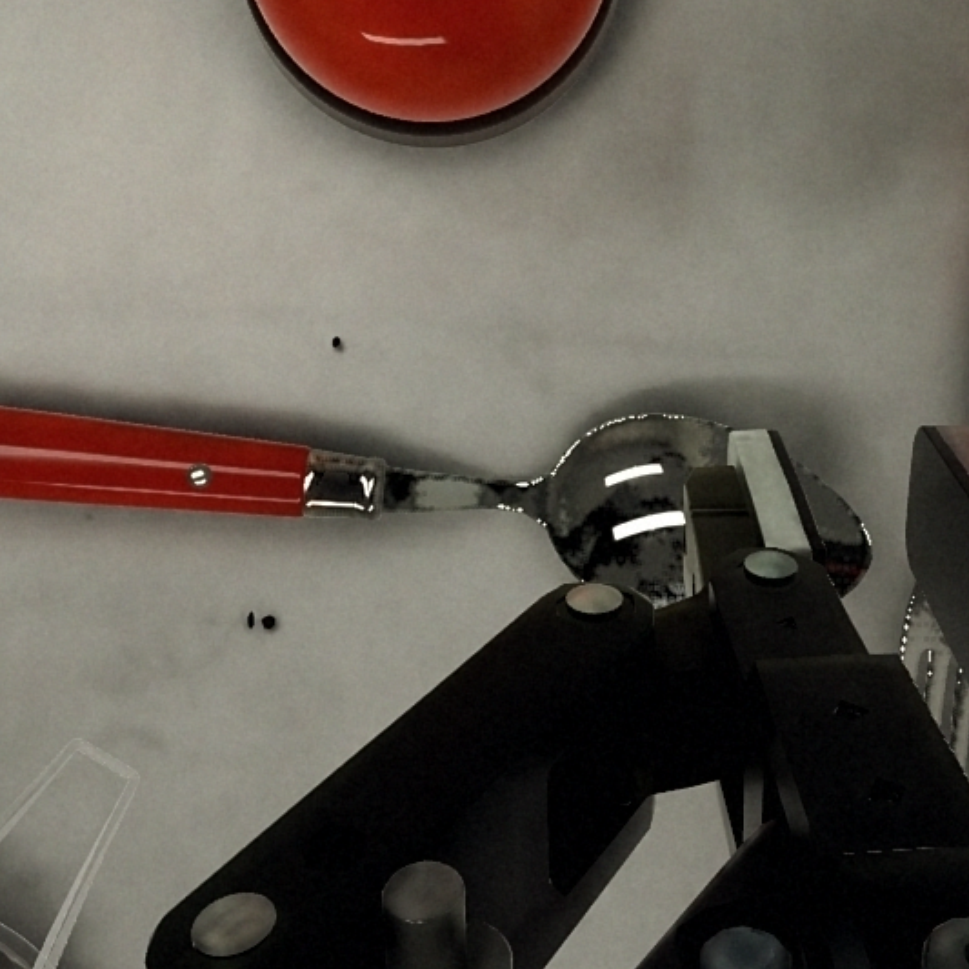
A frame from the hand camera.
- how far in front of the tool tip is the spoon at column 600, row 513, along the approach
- 2.5 inches
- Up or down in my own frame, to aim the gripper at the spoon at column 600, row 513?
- down
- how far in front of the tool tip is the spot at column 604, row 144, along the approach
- 3.3 inches
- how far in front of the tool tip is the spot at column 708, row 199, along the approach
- 3.2 inches
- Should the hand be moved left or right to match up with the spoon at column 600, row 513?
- left
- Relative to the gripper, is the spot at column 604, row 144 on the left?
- yes
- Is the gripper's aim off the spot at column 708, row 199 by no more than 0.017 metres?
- no
